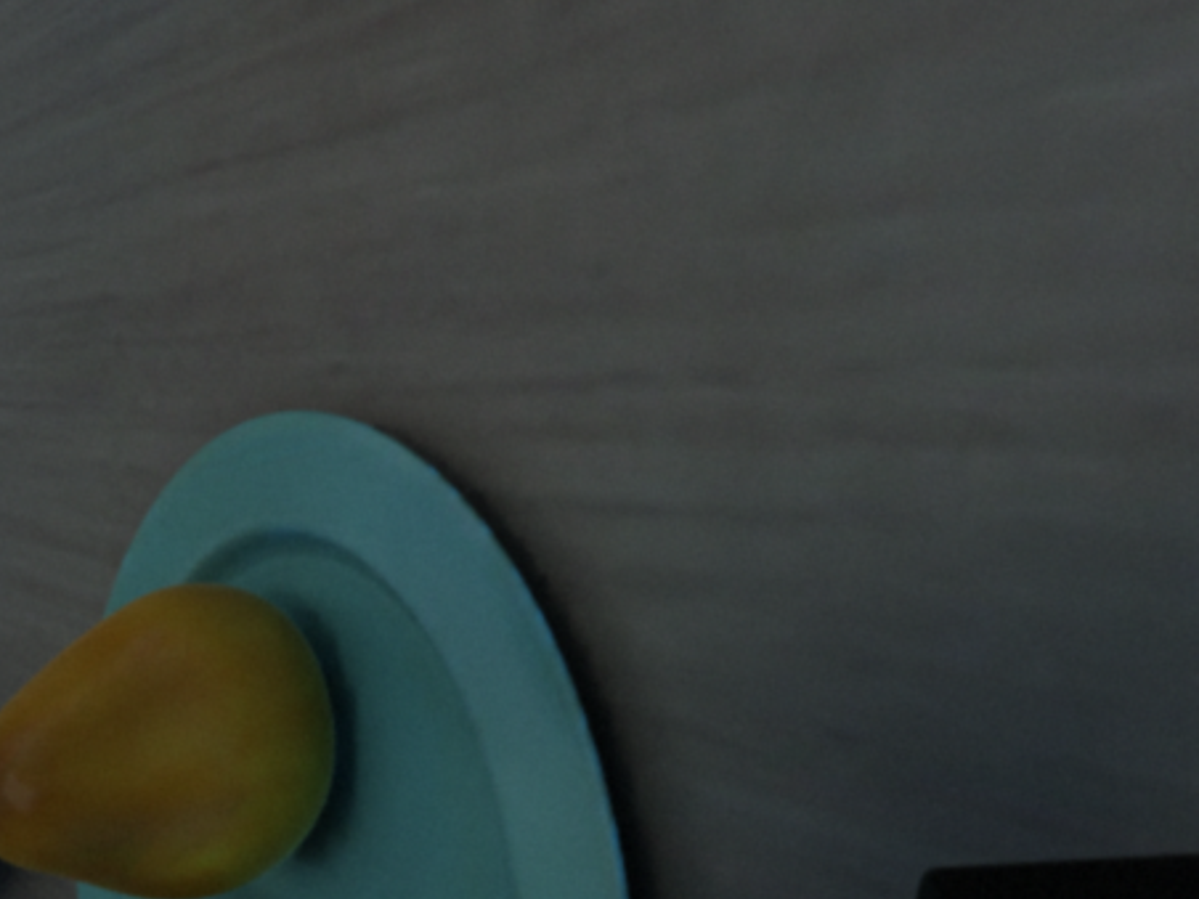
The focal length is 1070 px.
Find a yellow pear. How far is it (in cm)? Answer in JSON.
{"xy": [131, 751], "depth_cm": 22.6}
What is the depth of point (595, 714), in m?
0.219
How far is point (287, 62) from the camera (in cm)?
31.7
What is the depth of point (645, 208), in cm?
21.6
